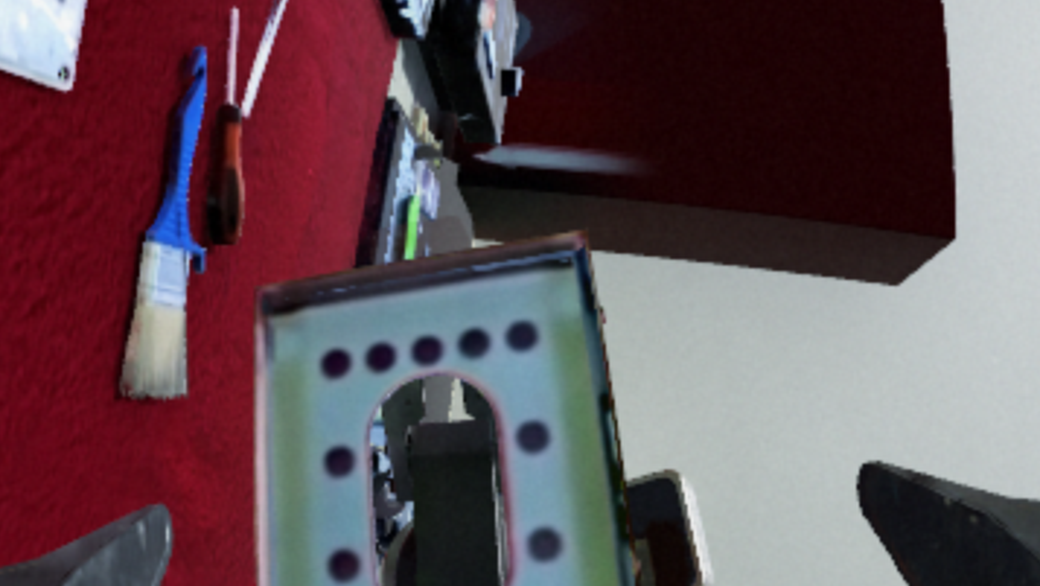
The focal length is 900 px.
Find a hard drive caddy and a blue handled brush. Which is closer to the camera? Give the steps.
Hard drive caddy: pixel (566, 534), depth ~ 16.7 cm
Blue handled brush: pixel (164, 360), depth ~ 45.3 cm
Comparison: 16.7 < 45.3
Closer to the camera: hard drive caddy
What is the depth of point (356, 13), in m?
0.72
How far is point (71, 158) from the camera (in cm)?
36.8
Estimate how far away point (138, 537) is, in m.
0.11
